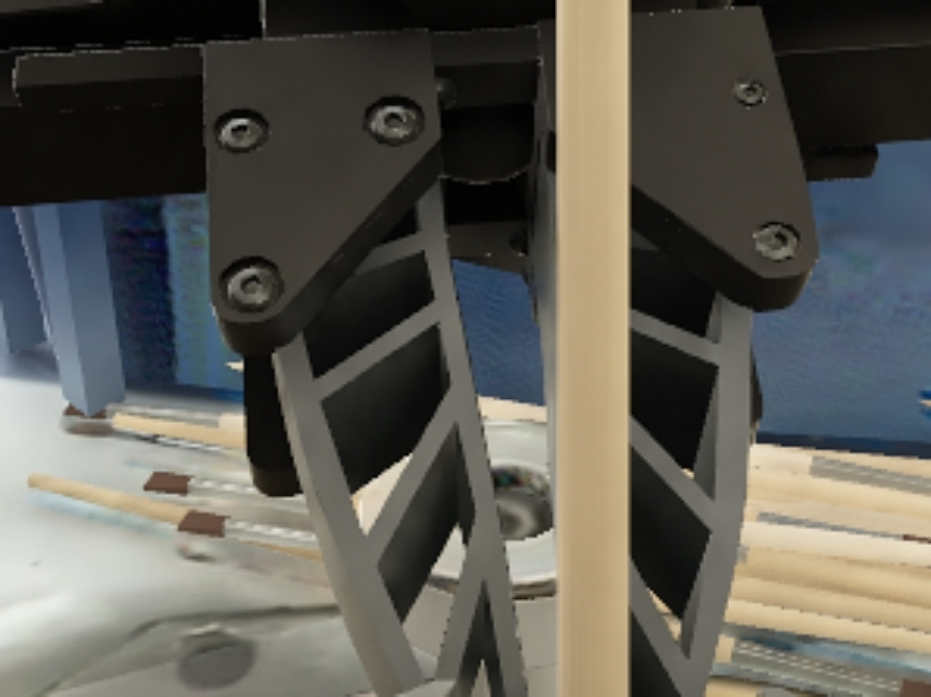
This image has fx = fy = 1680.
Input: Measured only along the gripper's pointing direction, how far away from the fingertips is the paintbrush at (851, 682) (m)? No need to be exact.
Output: 0.18 m
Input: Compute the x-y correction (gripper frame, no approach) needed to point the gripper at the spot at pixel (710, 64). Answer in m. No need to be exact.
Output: Right by 0.01 m, up by 0.04 m
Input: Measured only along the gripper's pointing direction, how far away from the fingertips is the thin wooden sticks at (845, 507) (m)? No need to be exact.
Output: 0.22 m
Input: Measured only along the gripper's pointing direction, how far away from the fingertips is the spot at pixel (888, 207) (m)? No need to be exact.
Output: 0.24 m
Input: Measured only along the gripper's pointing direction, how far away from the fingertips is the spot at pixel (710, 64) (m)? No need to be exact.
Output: 0.06 m
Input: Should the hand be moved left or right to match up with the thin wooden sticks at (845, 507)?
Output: Right
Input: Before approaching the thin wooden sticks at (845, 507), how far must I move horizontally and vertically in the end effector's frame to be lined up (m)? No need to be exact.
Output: Right by 0.05 m, down by 0.07 m
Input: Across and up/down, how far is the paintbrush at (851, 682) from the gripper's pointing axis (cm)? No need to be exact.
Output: Right by 4 cm, down by 9 cm
